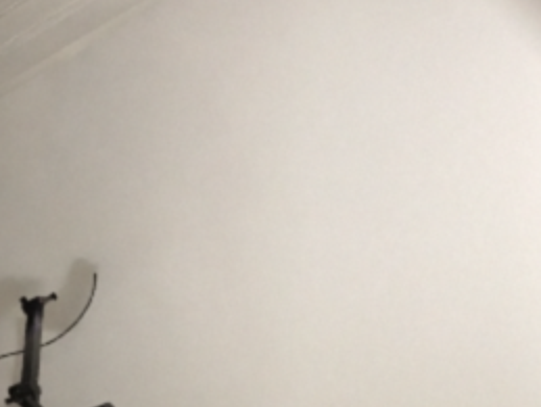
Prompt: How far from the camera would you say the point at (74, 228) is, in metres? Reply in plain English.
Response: Around 1.96 meters.

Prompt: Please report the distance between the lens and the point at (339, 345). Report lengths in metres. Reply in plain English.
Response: Looks like 1.66 meters.

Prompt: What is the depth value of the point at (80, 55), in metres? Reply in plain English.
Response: 2.05 meters or so.

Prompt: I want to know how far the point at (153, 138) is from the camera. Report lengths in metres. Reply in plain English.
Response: The depth is 1.92 meters.

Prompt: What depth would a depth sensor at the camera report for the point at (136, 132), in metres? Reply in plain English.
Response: 1.95 meters.

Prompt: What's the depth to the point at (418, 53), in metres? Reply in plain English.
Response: About 1.73 meters from the camera.

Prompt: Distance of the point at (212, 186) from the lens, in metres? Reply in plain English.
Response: The point at (212, 186) sits about 1.84 meters away.

